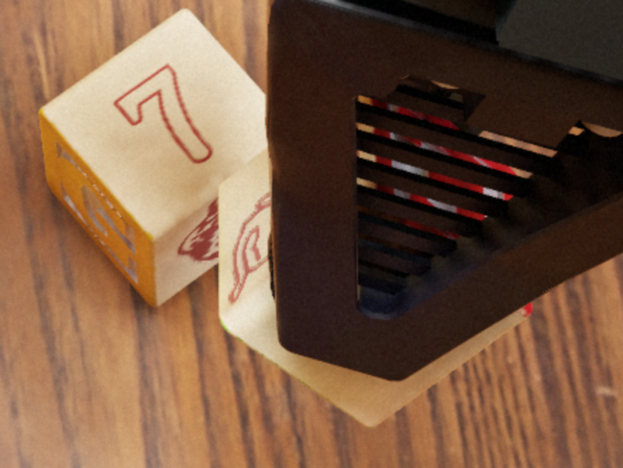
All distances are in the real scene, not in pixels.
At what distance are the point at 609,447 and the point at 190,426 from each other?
0.067m

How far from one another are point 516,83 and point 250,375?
166 mm

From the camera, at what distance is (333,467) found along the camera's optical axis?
0.544 m

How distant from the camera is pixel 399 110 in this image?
458 mm

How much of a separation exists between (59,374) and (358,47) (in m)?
0.172

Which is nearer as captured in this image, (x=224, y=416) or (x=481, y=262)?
(x=481, y=262)

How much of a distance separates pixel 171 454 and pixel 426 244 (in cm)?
12.0

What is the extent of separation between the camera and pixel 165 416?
547 mm

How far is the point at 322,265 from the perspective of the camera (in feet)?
1.418

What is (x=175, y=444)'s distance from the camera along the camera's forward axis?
54.5cm

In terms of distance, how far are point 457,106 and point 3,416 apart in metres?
0.151

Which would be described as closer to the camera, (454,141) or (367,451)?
(454,141)

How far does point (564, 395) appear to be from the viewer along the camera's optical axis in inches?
21.64

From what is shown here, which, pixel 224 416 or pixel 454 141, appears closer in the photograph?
pixel 454 141

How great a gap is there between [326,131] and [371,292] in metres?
0.042

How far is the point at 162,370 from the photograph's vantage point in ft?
1.805

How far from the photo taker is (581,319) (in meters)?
0.555

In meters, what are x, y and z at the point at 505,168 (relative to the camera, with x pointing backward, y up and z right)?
(-0.472, 0.009, 0.027)

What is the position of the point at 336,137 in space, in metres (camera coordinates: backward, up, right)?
(-0.407, 0.012, 0.003)

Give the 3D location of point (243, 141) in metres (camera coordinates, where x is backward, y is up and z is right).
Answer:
(-0.534, 0.015, -0.011)

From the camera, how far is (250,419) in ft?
1.795
